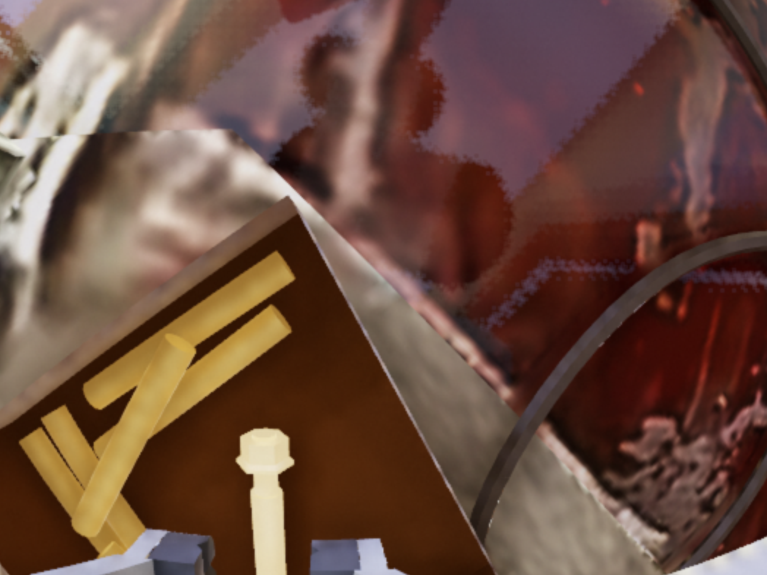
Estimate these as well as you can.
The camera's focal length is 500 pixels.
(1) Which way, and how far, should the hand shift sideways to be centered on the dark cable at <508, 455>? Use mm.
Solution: 63 millimeters to the right.
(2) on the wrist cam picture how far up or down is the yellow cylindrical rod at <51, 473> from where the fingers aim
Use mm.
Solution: 12 millimeters up.
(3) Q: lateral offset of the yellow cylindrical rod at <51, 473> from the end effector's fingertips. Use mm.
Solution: 60 millimeters to the left.
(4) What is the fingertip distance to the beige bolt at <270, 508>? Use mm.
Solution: 15 millimeters.
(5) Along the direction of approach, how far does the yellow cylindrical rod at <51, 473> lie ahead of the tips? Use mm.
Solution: 14 millimeters.
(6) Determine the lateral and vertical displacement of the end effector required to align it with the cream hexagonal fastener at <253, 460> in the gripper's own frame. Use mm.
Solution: 3 millimeters to the left, 23 millimeters up.
